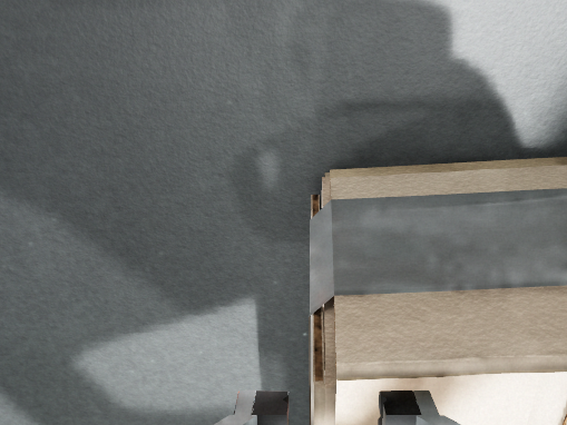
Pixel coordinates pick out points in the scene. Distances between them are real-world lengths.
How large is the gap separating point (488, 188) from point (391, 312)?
0.067m

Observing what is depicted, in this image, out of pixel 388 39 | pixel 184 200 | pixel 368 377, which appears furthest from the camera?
pixel 184 200

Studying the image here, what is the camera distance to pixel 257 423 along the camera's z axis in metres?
0.180

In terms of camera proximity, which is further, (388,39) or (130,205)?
(130,205)

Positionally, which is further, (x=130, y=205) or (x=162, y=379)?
(x=162, y=379)

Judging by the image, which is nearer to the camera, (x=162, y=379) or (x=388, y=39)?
(x=388, y=39)

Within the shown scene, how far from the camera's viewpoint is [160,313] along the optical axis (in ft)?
0.957

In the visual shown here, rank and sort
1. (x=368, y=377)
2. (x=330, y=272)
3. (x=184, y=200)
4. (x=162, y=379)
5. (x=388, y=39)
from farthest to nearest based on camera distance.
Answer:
(x=162, y=379) → (x=184, y=200) → (x=388, y=39) → (x=330, y=272) → (x=368, y=377)

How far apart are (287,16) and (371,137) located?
54mm

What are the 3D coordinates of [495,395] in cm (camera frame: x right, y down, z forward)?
(9.6, 8.3, 30.0)

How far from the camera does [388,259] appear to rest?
20.0 cm

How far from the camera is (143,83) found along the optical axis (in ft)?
0.761

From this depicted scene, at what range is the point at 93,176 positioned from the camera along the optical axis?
0.831 feet

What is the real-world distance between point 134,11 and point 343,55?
0.070m

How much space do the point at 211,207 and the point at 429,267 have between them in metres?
0.098

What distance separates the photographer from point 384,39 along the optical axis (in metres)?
0.222

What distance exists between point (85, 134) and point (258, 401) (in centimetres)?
11.7

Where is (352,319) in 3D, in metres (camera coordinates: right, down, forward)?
(0.019, 0.029, 0.182)

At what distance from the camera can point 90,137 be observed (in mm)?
244

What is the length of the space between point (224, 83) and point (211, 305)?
0.102 m

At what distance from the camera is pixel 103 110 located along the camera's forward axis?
0.238 m

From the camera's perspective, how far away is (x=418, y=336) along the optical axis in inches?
6.92

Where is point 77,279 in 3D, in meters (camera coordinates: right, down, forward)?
(-0.086, 0.028, 0.282)
